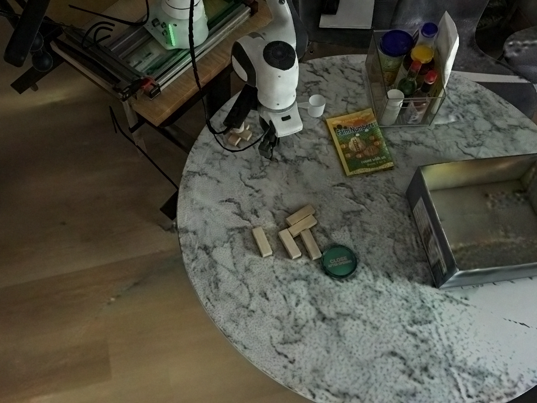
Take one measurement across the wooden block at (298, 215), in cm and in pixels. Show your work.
Real size ≈ 7.7 cm
Opposite edges: (287, 223), (312, 207)
Size in pixels = √((312 − 287)² + (223 − 207)²) = 30 px
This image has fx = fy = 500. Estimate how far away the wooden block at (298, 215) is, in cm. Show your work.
Distance from the camera = focal length × real size ÷ size in pixels = 500 × 7.7 ÷ 30 = 128.3 cm
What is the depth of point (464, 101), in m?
1.451
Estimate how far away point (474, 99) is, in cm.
145.2
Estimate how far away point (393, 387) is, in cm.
108.7
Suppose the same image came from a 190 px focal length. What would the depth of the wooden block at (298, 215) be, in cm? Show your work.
Distance from the camera = focal length × real size ÷ size in pixels = 190 × 7.7 ÷ 30 = 48.8 cm
